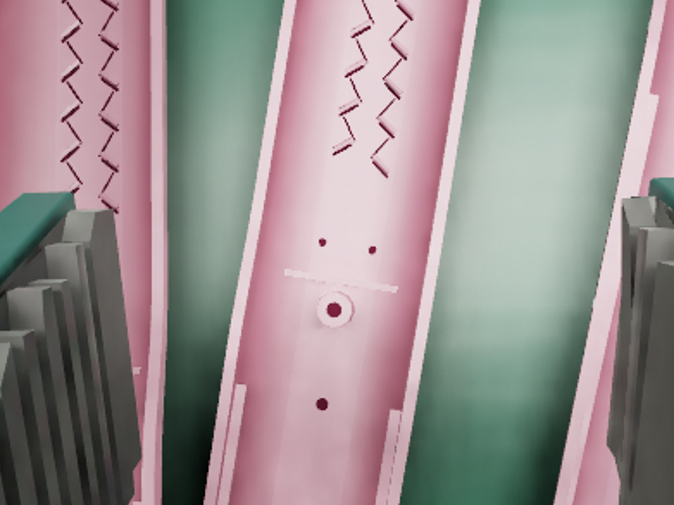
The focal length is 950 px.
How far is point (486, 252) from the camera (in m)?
0.15
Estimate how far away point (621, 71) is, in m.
0.15
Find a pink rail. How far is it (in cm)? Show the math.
Position in the image: (354, 381)
Opposite edges: (239, 271), (432, 303)
Apparent span = √((432 - 239)² + (303 - 271)²) = 196 px
True span ≈ 2.9 cm
Depth = focal length · true span / apparent span = 950 · 2.9 / 196 = 14.1 cm
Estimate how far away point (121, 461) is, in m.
0.07
